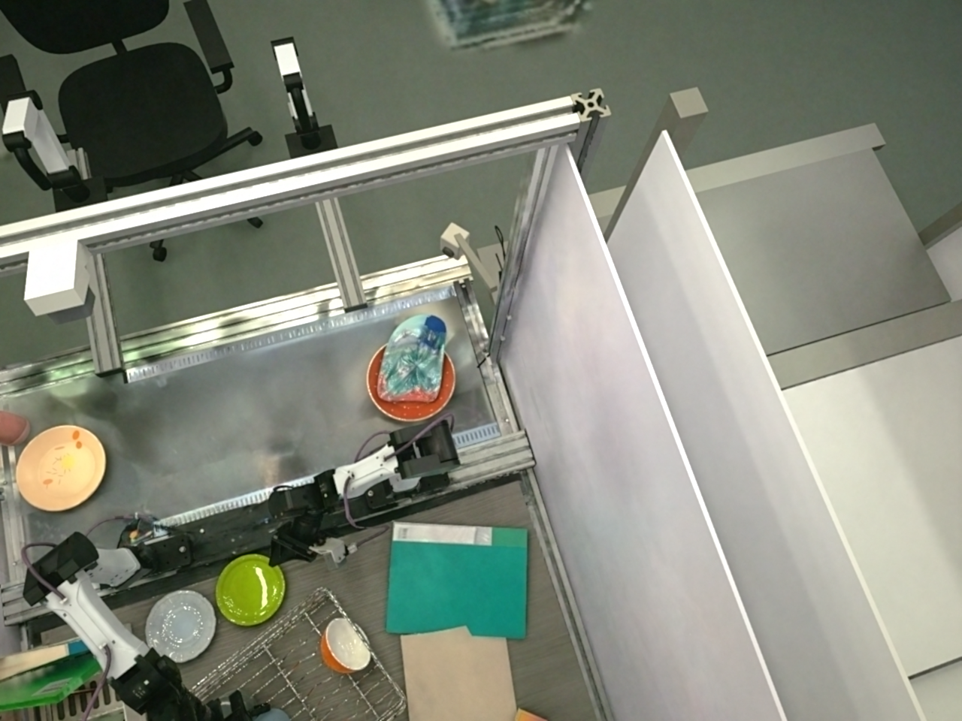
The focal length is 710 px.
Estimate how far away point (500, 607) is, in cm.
161.8
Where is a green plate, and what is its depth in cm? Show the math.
Location: (253, 603)
Edges: (227, 566), (273, 613)
Size in pixels = √((273 - 227)² + (613 - 566)²) = 66 px
True size ≈ 15.0 cm
Distance from the camera = focal length · true size / size in pixels = 710 · 15.0 / 66 = 161.4 cm
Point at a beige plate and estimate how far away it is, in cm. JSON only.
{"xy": [72, 458], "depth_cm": 166.8}
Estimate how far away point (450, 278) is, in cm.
186.4
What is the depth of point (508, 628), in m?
1.61
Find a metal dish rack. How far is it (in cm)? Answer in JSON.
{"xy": [375, 657], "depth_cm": 150.3}
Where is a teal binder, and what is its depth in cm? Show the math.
Location: (432, 577)
Edges: (389, 577), (526, 583)
Size in pixels = √((526 - 389)² + (583 - 577)²) = 137 px
True size ≈ 31.5 cm
Distance from the camera = focal length · true size / size in pixels = 710 · 31.5 / 137 = 163.2 cm
